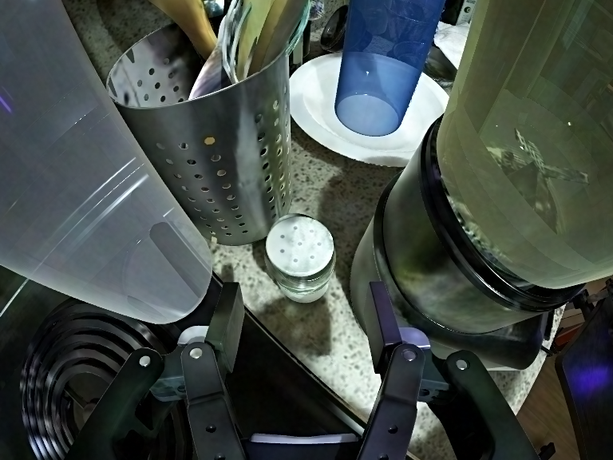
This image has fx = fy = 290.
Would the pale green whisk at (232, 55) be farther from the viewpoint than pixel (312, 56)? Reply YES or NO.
NO
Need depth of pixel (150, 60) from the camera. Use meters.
About 0.170 m
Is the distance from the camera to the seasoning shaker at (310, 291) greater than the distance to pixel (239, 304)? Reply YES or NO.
YES
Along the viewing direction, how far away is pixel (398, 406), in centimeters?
About 6.6 cm
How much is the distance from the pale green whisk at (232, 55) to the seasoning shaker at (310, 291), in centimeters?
About 15.8 cm
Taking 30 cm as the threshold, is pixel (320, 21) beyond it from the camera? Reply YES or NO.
YES
